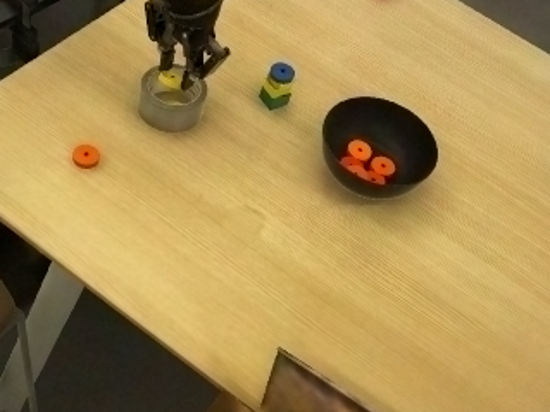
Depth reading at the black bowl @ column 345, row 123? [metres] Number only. 1.34
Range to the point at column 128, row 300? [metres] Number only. 1.10
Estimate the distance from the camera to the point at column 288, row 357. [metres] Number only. 1.01
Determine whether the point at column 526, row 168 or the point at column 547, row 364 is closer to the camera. point at column 547, row 364
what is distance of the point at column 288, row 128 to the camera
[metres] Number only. 1.35
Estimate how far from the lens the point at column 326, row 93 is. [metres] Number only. 1.41
